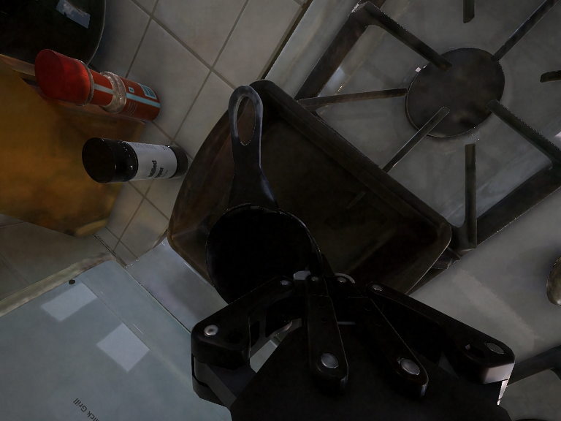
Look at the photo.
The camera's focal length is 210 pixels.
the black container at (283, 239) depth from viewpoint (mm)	197
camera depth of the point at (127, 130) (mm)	293
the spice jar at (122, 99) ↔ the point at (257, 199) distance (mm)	232
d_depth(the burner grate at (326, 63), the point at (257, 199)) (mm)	78
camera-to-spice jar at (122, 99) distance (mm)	247
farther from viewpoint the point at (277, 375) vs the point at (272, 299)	point at (272, 299)
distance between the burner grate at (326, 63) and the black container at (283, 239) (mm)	193
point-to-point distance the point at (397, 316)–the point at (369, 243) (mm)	126
